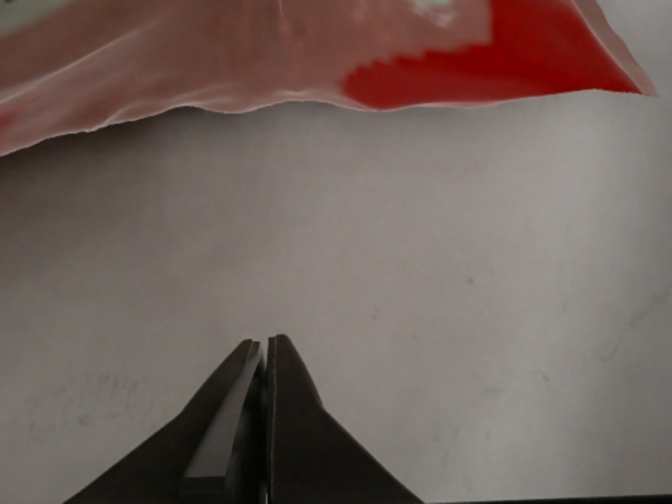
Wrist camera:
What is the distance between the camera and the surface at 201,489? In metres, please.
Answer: The surface at 201,489 sits about 0.08 m away.
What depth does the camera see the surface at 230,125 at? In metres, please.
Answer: Depth: 0.22 m.
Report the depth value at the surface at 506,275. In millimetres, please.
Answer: Somewhere near 222 mm.
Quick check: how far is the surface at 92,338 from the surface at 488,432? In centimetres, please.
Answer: Approximately 9 cm.
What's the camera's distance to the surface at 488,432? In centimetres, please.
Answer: 21 cm.
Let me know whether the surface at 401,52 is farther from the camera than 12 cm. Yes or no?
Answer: Yes
